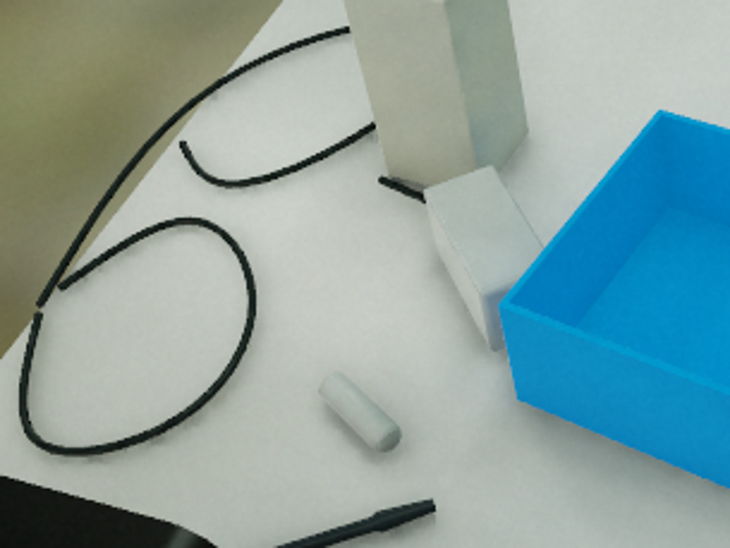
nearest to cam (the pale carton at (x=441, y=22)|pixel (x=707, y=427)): pixel (x=707, y=427)
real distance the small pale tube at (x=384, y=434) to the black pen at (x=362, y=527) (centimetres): 4.8
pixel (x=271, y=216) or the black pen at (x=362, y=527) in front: black pen at (x=362, y=527)
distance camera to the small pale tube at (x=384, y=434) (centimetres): 64.6
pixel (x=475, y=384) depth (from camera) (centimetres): 67.6
